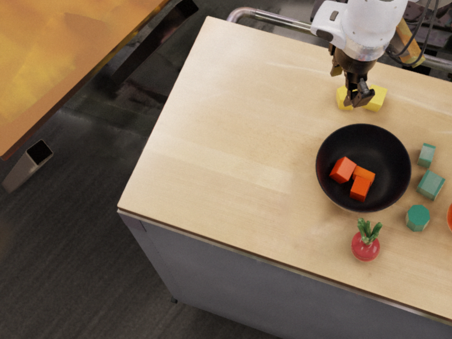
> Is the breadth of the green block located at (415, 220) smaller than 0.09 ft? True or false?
False.
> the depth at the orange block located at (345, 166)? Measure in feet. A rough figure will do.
About 4 ft.
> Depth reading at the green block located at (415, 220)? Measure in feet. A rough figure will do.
Estimated at 4 ft.
